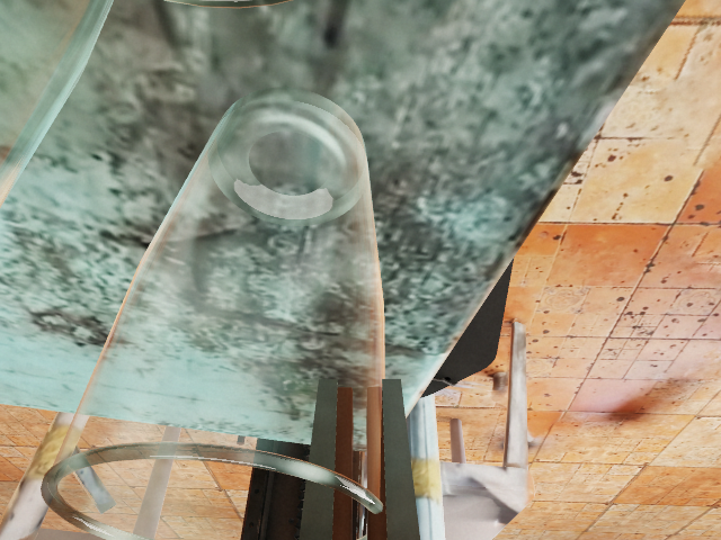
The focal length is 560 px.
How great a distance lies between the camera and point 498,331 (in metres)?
0.784

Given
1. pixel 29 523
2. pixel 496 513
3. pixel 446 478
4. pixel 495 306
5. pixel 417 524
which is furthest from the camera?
pixel 496 513

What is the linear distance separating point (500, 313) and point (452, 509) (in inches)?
22.41

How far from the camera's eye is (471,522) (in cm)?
119.3

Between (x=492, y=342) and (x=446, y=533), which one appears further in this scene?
(x=446, y=533)

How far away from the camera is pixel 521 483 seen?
3.452ft

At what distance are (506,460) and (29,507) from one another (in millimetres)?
837

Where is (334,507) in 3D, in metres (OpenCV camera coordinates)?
(-0.004, 0.040, 0.094)

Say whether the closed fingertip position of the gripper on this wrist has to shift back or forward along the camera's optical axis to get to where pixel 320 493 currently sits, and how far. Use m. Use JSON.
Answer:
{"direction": "back", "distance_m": 0.021}

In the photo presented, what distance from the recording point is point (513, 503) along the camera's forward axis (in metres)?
1.094

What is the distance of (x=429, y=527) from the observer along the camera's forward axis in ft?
2.808

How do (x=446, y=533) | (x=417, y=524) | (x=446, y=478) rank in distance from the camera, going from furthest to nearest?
(x=446, y=533) > (x=446, y=478) > (x=417, y=524)

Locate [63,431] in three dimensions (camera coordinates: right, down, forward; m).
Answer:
(-0.526, 0.287, 0.998)

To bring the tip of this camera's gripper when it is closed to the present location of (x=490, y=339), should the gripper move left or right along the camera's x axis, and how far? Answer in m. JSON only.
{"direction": "right", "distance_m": 0.185}

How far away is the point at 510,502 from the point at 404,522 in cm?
111.5

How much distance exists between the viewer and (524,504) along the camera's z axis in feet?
3.599

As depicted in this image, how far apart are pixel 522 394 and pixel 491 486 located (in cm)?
23.5

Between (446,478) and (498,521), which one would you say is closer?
(446,478)

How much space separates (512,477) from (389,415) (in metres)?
1.053

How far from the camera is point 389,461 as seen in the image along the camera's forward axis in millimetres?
100

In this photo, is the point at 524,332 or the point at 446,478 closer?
the point at 446,478

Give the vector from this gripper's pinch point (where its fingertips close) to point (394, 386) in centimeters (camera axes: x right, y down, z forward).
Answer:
(0.7, -0.5, -0.6)

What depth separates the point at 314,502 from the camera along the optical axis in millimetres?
95

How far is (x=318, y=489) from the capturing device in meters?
0.096

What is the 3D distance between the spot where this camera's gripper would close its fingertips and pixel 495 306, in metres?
0.649

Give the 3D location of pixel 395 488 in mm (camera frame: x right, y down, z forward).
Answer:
(6, 37, 96)
